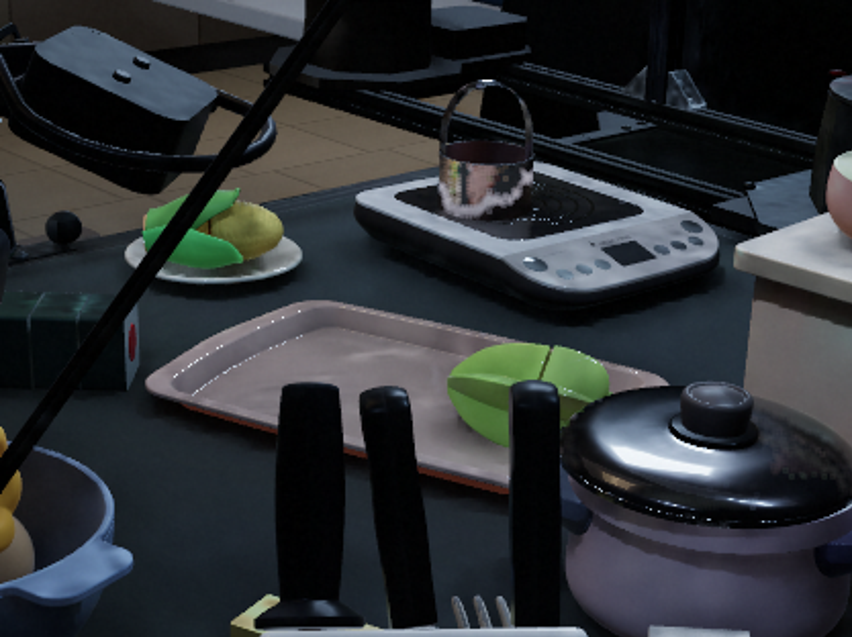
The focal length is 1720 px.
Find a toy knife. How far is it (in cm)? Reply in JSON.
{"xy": [524, 478], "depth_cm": 37.7}
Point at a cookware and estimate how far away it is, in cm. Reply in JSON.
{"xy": [810, 472], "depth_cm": 60.7}
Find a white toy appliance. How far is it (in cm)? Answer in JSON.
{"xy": [540, 258], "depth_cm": 93.7}
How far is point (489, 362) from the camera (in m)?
0.778
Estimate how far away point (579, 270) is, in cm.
93.7
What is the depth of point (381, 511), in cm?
37.7
